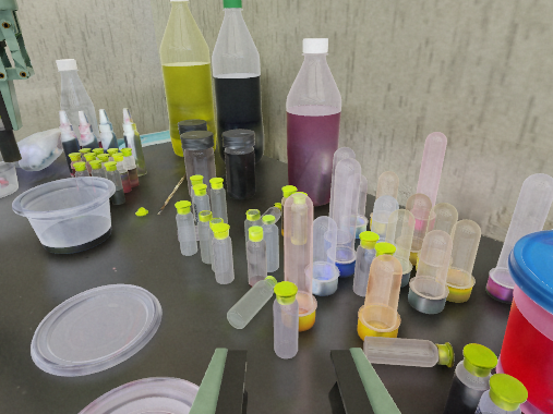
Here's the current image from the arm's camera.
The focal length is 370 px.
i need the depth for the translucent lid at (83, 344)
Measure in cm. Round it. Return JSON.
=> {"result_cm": 29}
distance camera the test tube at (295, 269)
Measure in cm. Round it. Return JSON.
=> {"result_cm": 27}
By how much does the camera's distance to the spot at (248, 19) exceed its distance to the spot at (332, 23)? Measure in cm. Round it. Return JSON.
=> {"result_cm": 13}
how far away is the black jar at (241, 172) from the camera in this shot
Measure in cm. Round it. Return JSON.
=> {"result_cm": 51}
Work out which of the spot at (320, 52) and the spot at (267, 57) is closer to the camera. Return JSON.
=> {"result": "spot at (320, 52)"}
